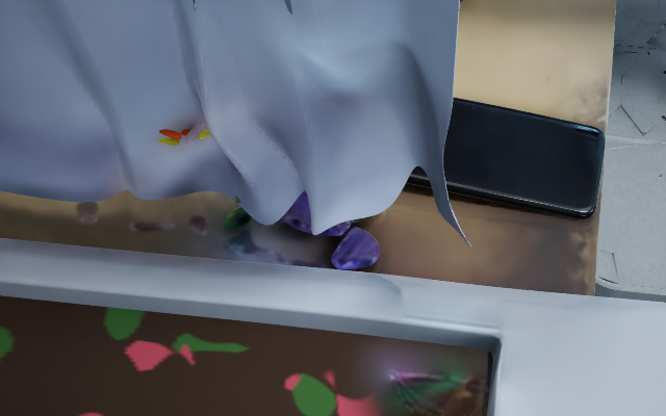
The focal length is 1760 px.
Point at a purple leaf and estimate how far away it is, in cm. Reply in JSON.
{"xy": [364, 252], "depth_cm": 129.9}
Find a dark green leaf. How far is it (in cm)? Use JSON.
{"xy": [240, 215], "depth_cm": 131.7}
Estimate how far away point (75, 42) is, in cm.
115.4
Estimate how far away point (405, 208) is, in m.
1.331
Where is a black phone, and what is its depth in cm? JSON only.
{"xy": [518, 166], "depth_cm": 133.2}
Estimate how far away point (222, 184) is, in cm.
130.6
